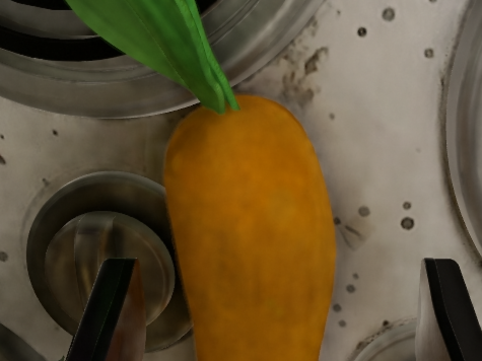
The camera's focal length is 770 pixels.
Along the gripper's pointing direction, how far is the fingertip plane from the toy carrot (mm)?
Approximately 16 mm.

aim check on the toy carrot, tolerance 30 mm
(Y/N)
Y

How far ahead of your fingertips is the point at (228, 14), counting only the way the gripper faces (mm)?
The point at (228, 14) is 55 mm ahead.

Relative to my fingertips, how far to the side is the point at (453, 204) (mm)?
Best guess: 43 mm to the right.

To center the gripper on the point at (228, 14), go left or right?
Looks like left.

